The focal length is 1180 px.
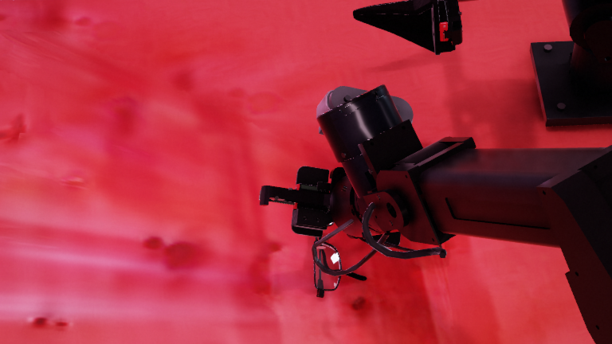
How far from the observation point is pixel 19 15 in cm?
132.0

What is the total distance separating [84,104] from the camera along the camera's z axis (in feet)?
4.044

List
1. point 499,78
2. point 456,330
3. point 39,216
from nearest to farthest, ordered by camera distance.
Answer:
point 456,330 < point 39,216 < point 499,78

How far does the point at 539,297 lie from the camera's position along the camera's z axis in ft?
3.511

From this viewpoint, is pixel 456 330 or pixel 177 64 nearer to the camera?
pixel 456 330

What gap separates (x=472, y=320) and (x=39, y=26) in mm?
592

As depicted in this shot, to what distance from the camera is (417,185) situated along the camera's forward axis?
0.849 meters

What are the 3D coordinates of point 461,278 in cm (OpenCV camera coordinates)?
(14.4, 9.8, 108.5)

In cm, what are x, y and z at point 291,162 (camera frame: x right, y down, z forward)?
(-1.5, -1.0, 117.7)

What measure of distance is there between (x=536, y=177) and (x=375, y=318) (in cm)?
39.1

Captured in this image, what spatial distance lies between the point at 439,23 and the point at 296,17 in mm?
301

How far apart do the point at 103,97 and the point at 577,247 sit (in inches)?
27.64

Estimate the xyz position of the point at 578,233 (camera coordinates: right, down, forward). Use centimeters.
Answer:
(14.9, 3.4, 64.3)

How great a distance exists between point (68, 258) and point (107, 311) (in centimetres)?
7.3

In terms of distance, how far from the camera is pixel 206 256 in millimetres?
1107

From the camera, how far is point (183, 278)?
1.092 meters

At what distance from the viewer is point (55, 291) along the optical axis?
1086mm

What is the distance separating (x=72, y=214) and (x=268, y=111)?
9.01 inches

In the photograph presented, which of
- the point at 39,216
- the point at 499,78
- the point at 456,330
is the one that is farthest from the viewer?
the point at 499,78

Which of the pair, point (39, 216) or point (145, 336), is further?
point (39, 216)

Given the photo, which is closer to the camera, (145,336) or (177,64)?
(145,336)

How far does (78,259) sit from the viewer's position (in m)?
1.108

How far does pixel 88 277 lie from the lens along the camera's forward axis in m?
1.095
